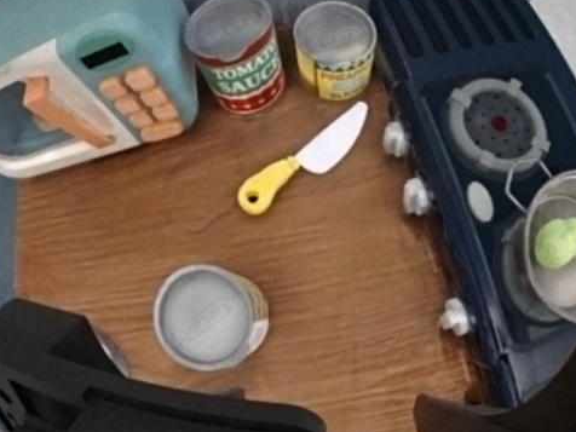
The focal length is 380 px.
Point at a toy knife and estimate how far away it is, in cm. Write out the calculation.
Location: (276, 174)
Endpoints: (241, 206), (364, 121)
Span in the image = √((364 - 241)² + (206 - 121)²) = 150 px
Real span ≈ 12.1 cm
Distance from the camera = focal length × real span / span in the image = 380 × 12.1 / 150 = 30.7 cm
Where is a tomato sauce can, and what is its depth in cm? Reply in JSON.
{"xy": [238, 87], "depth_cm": 27.8}
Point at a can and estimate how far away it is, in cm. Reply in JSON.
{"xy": [255, 295], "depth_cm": 23.9}
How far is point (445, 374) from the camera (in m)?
0.248
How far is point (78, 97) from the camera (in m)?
0.218
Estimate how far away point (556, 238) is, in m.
0.203
